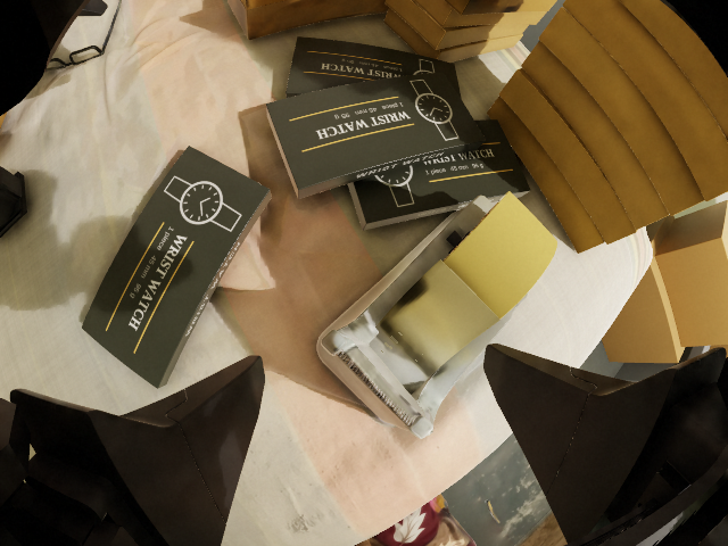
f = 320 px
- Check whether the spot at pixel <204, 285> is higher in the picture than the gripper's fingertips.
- Yes
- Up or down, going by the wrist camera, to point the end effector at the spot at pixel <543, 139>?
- Up
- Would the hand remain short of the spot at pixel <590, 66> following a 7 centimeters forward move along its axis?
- Yes
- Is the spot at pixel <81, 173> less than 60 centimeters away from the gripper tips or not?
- Yes
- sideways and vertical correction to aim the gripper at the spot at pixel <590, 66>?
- Right 20.5 centimeters and up 19.1 centimeters
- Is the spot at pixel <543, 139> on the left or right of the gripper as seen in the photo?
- Right
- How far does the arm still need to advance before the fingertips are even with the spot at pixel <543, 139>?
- 21.2 centimeters
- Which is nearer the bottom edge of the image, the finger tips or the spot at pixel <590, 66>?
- The finger tips
